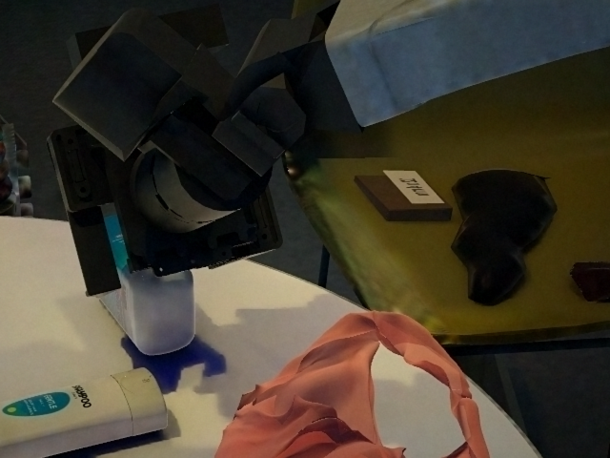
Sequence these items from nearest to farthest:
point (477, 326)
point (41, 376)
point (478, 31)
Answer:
point (478, 31), point (41, 376), point (477, 326)

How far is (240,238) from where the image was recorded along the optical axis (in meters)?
1.27

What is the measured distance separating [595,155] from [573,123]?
45 mm

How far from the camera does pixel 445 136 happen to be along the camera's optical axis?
238.9 cm

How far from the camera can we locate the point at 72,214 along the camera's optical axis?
1.27m

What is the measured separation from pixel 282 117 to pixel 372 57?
2.31 inches

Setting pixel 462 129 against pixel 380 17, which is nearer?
pixel 380 17

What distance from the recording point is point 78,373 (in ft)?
4.38

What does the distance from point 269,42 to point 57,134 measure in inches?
7.15

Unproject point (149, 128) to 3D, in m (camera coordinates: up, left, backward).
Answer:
(0.055, 0.085, -1.155)

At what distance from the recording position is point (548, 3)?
107.7 cm

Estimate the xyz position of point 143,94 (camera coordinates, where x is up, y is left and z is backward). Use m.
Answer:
(0.073, 0.088, -1.152)

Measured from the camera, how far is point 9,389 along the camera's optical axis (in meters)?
1.32

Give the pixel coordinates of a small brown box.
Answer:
(427,205)

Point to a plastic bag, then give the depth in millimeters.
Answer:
[299, 417], 1011 millimeters

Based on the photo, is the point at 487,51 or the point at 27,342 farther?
the point at 27,342

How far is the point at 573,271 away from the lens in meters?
2.17

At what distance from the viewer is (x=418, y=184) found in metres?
2.31

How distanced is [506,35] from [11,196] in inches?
78.40
